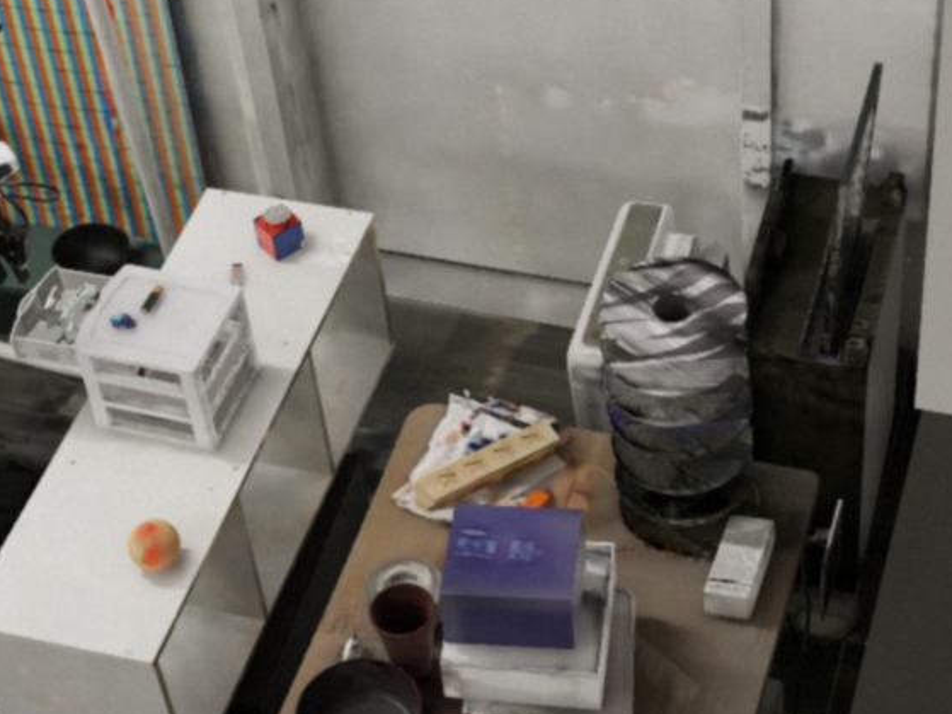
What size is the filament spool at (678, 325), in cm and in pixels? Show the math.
Actual size ≈ 19.3 cm
Edges: (601, 325), (745, 325)
Size in the image = 745 − 601 = 144 px
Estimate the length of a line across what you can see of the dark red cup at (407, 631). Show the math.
Actual size ≈ 7.8 cm
Edges: (376, 629), (432, 633)
Size in the image = √((432 − 376)² + (633 − 629)²) = 56 px
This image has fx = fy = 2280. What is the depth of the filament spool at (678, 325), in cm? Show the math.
Distance from the camera = focal length × actual size ÷ size in the image = 2280 × 19.3 ÷ 144 = 305.6 cm
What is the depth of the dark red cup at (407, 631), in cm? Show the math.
Distance from the camera = focal length × actual size ÷ size in the image = 2280 × 7.8 ÷ 56 = 317.6 cm
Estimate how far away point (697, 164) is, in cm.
436.7
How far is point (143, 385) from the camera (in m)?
3.325
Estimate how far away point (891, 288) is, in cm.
397.9
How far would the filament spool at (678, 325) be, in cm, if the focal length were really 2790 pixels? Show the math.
Distance from the camera = focal length × actual size ÷ size in the image = 2790 × 19.3 ÷ 144 = 373.9 cm
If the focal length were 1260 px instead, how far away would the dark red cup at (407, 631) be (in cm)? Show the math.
Distance from the camera = focal length × actual size ÷ size in the image = 1260 × 7.8 ÷ 56 = 175.5 cm
